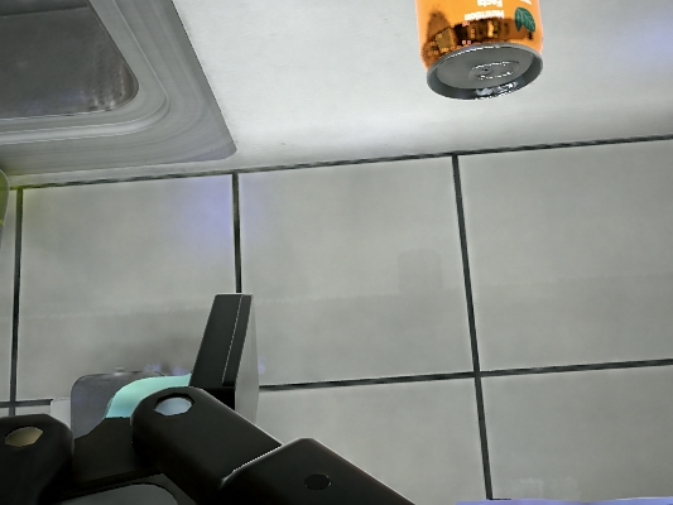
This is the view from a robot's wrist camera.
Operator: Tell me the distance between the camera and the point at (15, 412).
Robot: 74.9 centimetres
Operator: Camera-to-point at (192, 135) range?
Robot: 70.4 centimetres
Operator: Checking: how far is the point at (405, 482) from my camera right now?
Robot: 71.4 centimetres
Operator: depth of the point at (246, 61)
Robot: 59.6 centimetres
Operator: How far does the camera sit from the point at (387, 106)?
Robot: 68.2 centimetres
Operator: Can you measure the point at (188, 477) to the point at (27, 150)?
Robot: 66.6 centimetres
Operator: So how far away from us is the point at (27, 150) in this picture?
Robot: 71.3 centimetres
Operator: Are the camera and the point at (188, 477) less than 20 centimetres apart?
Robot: Yes
